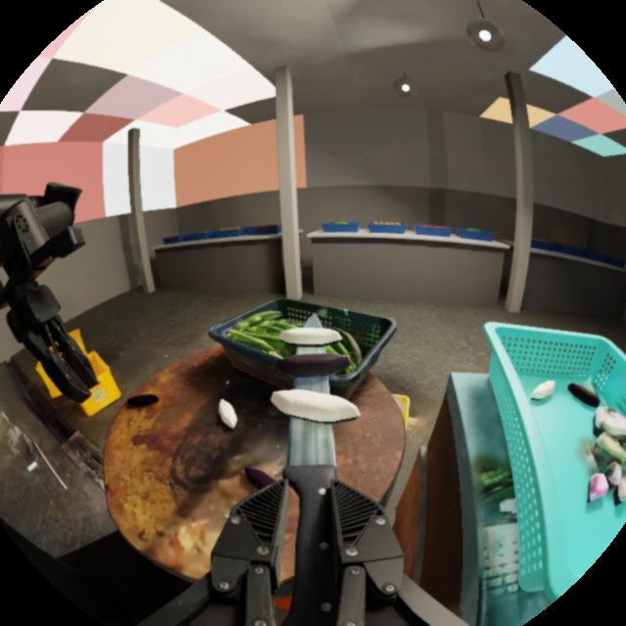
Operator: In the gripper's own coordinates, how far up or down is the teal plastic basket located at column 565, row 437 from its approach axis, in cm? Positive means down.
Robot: 5.3
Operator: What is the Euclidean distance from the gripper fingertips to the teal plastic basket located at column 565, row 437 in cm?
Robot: 35.8
